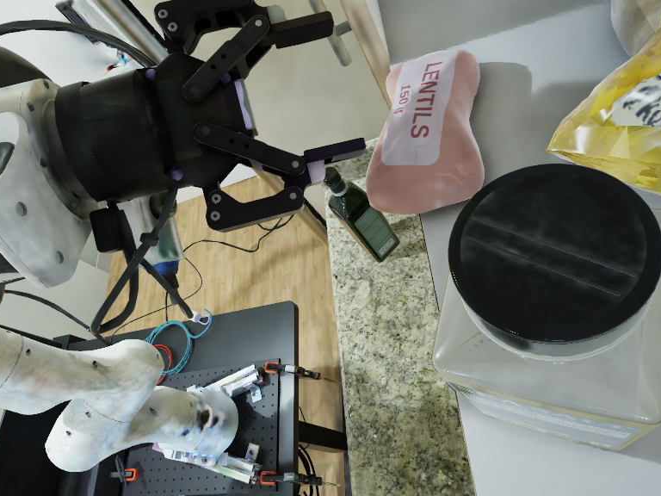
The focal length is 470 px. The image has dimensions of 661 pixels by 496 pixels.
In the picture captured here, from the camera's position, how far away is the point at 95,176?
26.4 cm

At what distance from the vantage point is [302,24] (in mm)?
288

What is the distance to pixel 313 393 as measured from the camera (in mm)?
2013

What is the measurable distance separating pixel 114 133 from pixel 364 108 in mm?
826

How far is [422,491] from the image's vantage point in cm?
86.1

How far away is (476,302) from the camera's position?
0.134 m

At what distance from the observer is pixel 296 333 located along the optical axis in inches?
49.01

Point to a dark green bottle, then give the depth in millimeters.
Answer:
(359, 224), 942 millimeters

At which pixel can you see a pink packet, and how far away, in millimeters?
[441,85], 335 millimeters

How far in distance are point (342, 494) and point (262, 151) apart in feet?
5.949

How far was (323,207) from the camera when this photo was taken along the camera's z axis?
1350mm

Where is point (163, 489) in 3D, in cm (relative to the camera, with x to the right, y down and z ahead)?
(-42.1, 60.7, 118.6)

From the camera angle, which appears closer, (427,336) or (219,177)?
(219,177)

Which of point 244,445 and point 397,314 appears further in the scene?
point 244,445

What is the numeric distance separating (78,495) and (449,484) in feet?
3.082

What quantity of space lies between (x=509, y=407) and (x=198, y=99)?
231 mm

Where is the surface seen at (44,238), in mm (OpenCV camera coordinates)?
(-142, -5, 234)

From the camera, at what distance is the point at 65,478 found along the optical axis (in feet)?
3.922

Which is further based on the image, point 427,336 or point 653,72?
point 427,336
